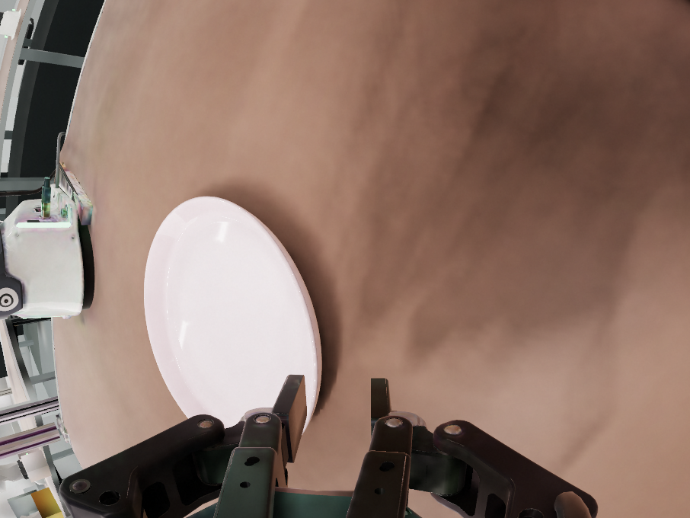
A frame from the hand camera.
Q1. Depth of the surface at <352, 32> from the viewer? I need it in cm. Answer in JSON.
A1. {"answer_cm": 18.6}

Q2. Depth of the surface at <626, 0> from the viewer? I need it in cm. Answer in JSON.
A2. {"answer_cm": 10.7}

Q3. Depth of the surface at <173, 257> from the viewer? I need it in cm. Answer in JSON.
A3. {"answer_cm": 28.3}

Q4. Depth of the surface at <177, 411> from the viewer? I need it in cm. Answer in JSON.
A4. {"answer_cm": 32.9}

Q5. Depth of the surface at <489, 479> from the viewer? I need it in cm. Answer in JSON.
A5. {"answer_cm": 8.3}

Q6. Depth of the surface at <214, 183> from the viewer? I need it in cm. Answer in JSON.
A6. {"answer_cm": 25.8}

